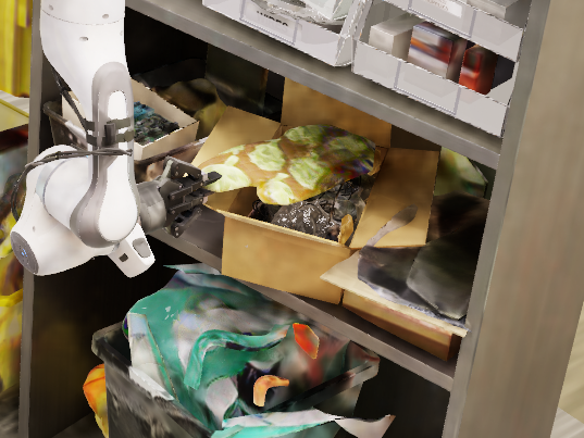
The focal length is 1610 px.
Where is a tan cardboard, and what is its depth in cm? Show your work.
Pixel: (363, 297)
Edges: (335, 265), (453, 355)
Span in the image = √((453 − 335)² + (355 − 265)²) = 148 px
True span ≈ 22.5 cm
Distance = focal length × true span ÷ span in the image = 1610 × 22.5 ÷ 148 = 244.8 cm
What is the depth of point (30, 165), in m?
2.191
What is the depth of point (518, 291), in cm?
239.8
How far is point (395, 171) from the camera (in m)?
2.644
